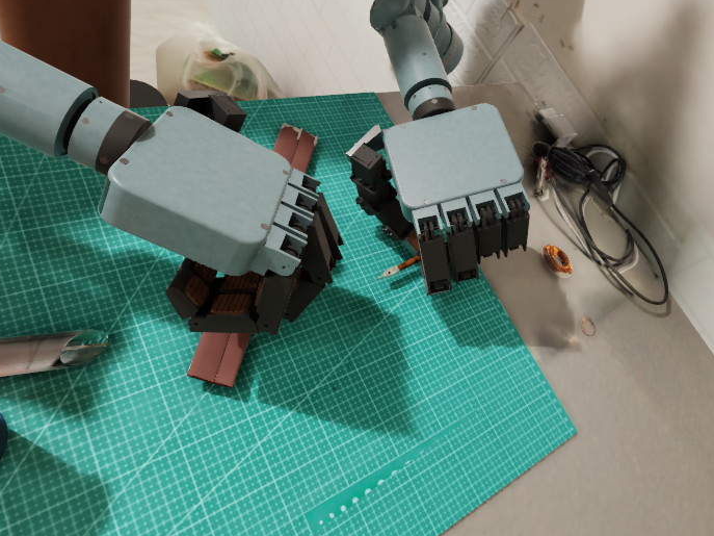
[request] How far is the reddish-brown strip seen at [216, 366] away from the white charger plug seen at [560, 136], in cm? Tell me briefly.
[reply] It comes to 55.3 cm.
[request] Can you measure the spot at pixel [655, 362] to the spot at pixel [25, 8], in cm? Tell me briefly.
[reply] It comes to 86.0 cm.
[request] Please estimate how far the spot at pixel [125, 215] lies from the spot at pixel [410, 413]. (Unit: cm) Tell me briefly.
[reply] Roughly 28.2 cm.
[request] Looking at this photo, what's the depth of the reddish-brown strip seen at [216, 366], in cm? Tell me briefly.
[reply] Maybe 39.4 cm.
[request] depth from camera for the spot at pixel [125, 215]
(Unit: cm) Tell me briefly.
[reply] I'd estimate 28.7 cm.
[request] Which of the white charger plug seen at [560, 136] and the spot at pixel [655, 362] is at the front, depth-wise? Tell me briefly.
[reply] I'd say the spot at pixel [655, 362].
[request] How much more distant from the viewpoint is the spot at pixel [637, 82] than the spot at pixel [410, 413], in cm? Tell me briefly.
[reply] My estimate is 20.8 cm.
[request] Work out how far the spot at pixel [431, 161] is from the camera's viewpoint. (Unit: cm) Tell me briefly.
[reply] Close to 43.6 cm.
